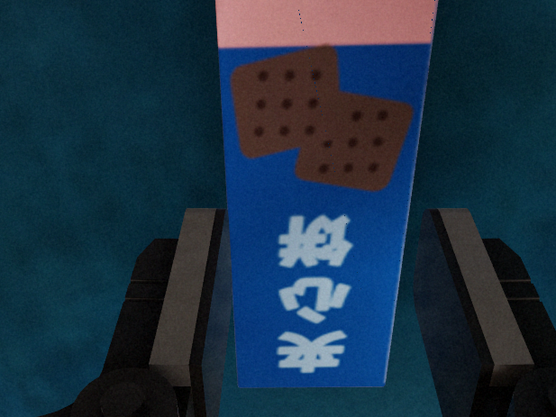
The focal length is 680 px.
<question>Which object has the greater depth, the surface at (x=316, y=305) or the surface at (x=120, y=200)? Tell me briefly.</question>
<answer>The surface at (x=120, y=200), I'd say.</answer>
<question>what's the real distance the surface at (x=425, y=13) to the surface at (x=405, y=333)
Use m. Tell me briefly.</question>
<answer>Looks like 0.165 m.</answer>
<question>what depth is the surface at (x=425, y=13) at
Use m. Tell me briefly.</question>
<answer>I'd say 0.158 m.</answer>
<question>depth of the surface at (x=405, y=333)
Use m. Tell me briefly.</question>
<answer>The depth is 0.289 m.</answer>
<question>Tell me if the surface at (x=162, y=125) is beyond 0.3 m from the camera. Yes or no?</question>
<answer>no</answer>
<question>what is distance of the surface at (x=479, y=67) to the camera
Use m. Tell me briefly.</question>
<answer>Depth: 0.220 m.</answer>
